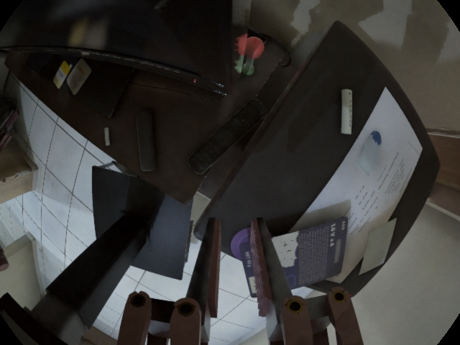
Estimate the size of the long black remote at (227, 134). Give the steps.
True size ≈ 19.3 cm
Opposite edges: (191, 168), (261, 104)
Size in pixels = √((261 − 191)² + (168 − 104)²) = 95 px
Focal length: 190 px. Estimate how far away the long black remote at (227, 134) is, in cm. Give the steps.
Distance = focal length × true size / size in pixels = 190 × 19.3 / 95 = 38.6 cm
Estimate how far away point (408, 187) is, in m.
0.171
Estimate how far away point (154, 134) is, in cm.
38.1
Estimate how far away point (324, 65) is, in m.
0.142
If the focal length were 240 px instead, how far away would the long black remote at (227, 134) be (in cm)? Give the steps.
Distance = focal length × true size / size in pixels = 240 × 19.3 / 95 = 48.8 cm
